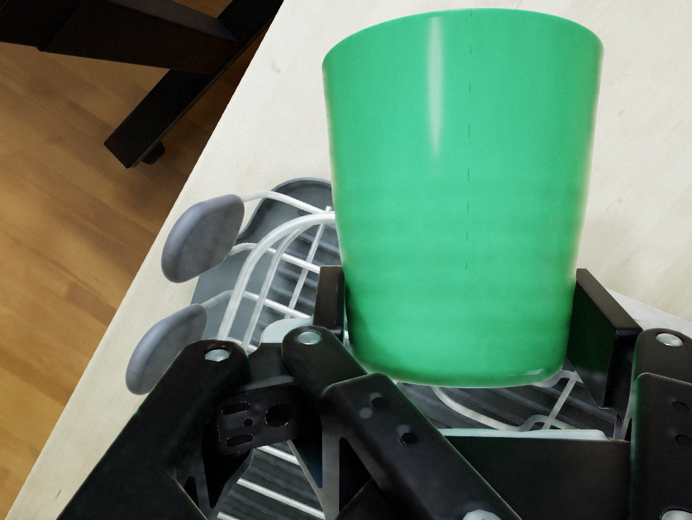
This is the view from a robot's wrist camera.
how far between the point at (118, 45) and the green cup seen at (418, 186)
(in cm) Leave out the unit.

74.1

how far between the point at (466, 25) and the point at (459, 120)
(in cm) Leave out the unit.

2.0

how far between the point at (452, 404) and the point at (345, 459)
(in cm) Leave out the unit.

21.2

how far between the point at (293, 439) and the point at (453, 215)
(in cm) Leave out the unit.

6.0

